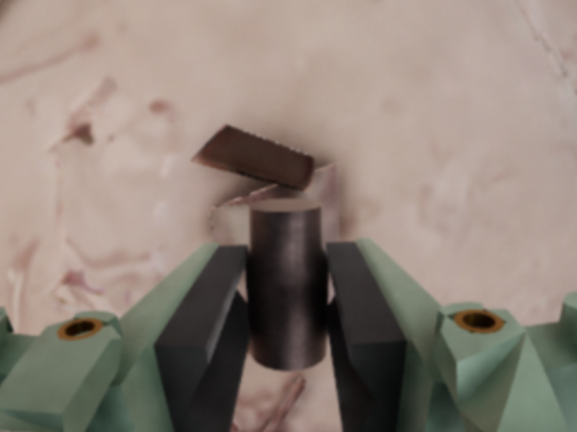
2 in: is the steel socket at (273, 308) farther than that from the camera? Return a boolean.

True

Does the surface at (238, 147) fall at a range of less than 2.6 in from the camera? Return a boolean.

False

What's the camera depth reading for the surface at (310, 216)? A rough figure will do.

3 in

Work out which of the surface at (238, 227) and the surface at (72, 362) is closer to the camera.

The surface at (72, 362)

